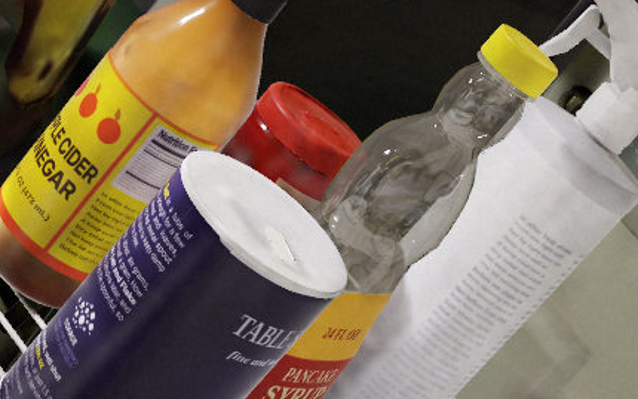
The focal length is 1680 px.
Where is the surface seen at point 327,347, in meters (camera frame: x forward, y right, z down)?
(0.801, 0.004, 0.071)

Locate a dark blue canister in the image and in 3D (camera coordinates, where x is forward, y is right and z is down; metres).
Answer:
(162,319), at (0.667, -0.062, 0.047)

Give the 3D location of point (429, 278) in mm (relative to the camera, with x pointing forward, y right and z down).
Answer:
(884, 58, 41)

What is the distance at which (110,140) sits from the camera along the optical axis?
0.77 metres

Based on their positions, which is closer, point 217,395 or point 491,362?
point 217,395

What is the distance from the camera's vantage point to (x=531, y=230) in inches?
34.04

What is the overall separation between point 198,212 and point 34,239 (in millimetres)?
156

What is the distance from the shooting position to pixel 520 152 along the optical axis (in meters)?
0.87

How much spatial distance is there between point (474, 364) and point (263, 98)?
0.600ft

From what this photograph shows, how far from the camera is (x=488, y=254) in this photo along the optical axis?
871 mm

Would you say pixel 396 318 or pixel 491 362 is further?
pixel 491 362

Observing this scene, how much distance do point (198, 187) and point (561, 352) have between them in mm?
1702

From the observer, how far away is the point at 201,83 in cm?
76.2

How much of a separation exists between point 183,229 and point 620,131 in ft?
0.98

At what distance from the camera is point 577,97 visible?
2345 millimetres

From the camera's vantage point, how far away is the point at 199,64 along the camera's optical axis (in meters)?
0.76

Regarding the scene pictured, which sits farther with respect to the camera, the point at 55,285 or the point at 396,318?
the point at 396,318

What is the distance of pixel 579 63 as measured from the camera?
2.37 m
